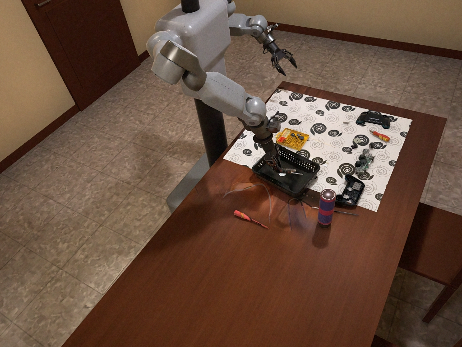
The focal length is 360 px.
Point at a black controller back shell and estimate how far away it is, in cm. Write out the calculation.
Location: (381, 120)
Endpoints: (358, 116), (389, 122)
Apparent size = √((389 - 358)² + (122 - 116)²) = 32 px
Real size ≈ 14.4 cm
Depth = focal length × real size / apparent size = 360 × 14.4 / 32 = 162.0 cm
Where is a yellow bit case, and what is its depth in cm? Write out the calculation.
Location: (297, 145)
Endpoints: (277, 133), (305, 143)
Apparent size = √((305 - 277)² + (143 - 133)²) = 30 px
Real size ≈ 15.1 cm
Depth = focal length × real size / apparent size = 360 × 15.1 / 30 = 181.2 cm
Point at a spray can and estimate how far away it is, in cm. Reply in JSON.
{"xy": [327, 218], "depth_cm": 131.8}
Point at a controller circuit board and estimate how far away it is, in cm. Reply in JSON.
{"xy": [359, 168], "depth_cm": 152.9}
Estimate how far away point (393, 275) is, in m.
1.219
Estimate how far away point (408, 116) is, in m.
1.744
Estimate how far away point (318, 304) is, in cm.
118.0
